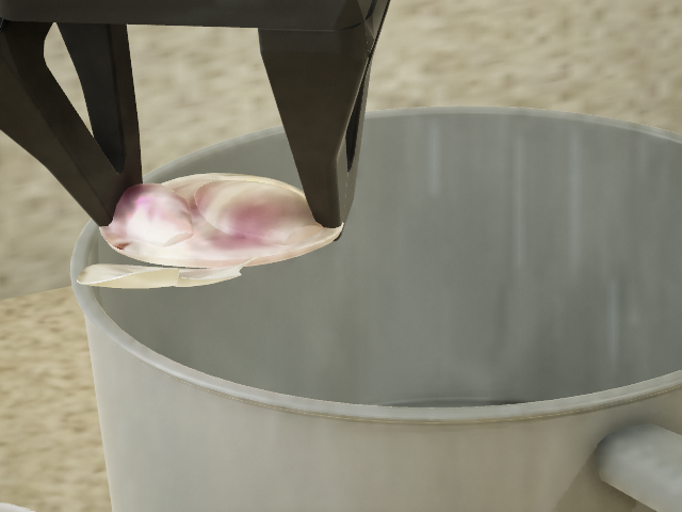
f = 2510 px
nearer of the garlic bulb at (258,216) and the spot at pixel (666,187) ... The garlic bulb at (258,216).
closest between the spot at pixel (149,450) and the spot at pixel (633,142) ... The spot at pixel (149,450).
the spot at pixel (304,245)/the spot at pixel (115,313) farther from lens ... The spot at pixel (115,313).
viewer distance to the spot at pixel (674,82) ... 0.819 m.
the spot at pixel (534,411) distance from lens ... 0.495 m.
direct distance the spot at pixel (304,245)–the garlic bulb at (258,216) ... 0.012 m.
